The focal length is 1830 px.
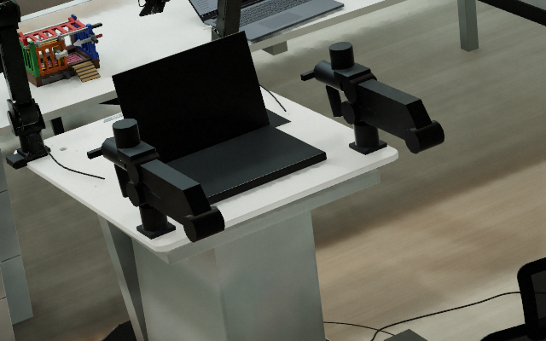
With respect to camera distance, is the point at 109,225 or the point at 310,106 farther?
the point at 310,106

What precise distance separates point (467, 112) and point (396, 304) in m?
1.33

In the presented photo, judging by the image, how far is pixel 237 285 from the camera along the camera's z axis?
14.517 feet

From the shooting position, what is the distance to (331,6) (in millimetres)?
5385

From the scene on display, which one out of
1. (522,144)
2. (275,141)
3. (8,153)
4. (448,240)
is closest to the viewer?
(275,141)

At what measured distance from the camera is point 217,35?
490.8 cm

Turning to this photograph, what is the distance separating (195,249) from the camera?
4.22 m

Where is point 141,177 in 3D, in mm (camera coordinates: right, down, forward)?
(-296, 16, 4105)

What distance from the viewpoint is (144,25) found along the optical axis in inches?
214.86

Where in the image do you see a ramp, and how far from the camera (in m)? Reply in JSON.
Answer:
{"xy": [87, 71], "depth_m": 5.126}

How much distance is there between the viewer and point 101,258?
575.8 cm

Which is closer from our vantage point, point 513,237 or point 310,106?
point 513,237

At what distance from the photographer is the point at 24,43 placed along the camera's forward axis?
504.7 centimetres

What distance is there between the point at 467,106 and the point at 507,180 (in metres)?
0.62

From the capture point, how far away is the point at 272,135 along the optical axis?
4560 millimetres

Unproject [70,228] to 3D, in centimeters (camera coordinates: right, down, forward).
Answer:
(-66.2, 19.1, 597.2)

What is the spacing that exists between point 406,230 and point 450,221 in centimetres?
14.3

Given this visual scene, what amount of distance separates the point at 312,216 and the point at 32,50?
4.003ft
